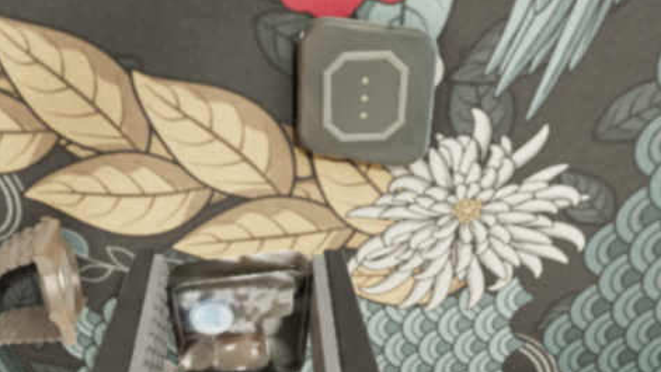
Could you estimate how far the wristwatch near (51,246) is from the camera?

approximately 19 centimeters

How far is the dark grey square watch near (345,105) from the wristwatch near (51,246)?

approximately 10 centimeters

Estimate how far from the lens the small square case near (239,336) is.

approximately 16 centimeters

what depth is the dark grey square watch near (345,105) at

approximately 18 centimeters

